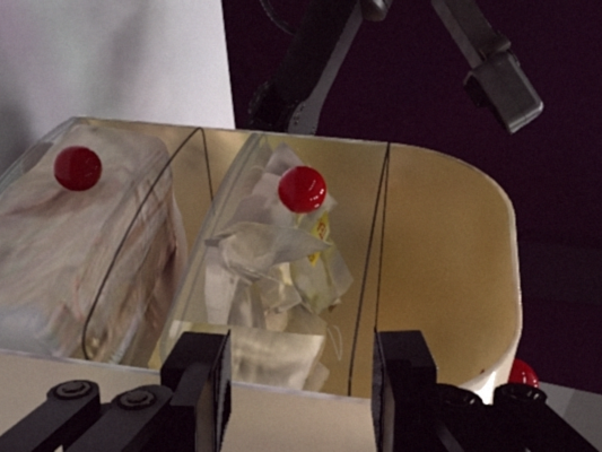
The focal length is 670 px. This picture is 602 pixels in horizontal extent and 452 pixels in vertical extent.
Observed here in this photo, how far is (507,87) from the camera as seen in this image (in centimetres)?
36.5

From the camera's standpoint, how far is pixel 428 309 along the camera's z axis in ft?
1.089

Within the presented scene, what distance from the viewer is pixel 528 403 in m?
0.093

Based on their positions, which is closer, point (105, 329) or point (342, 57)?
point (105, 329)

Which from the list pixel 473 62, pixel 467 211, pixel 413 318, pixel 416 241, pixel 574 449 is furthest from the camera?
pixel 473 62

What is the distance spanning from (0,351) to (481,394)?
0.145 m

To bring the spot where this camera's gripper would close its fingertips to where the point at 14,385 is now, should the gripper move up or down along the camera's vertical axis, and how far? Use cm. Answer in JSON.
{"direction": "down", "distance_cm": 2.4}

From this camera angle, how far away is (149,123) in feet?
0.980

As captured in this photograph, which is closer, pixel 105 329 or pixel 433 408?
pixel 433 408

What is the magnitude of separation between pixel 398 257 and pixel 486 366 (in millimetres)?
72

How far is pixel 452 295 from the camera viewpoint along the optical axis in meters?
0.314

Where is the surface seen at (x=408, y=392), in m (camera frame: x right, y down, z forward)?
(0.016, 0.024, 0.097)

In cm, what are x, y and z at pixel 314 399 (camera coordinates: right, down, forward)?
(0.4, 4.9, 18.9)

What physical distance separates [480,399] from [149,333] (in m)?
0.199

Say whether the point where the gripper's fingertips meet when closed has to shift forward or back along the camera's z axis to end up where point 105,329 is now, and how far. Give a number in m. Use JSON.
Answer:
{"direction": "forward", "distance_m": 0.112}

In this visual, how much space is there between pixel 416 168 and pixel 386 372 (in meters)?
0.189

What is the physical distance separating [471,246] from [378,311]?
77mm

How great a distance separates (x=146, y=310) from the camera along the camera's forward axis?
27.0 centimetres

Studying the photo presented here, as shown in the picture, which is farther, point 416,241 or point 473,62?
point 473,62

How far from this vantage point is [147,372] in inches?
7.74

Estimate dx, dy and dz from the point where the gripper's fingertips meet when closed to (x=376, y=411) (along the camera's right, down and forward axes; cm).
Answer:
(1.3, 0.5, -1.3)

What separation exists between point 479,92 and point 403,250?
4.69 inches

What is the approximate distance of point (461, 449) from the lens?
0.271 ft

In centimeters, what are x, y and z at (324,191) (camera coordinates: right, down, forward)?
(0.8, -1.1, 22.2)

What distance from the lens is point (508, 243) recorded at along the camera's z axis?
240 millimetres

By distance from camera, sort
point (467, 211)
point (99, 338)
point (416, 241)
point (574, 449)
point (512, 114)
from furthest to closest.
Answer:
1. point (512, 114)
2. point (416, 241)
3. point (467, 211)
4. point (99, 338)
5. point (574, 449)

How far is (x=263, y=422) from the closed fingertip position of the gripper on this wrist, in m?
0.083
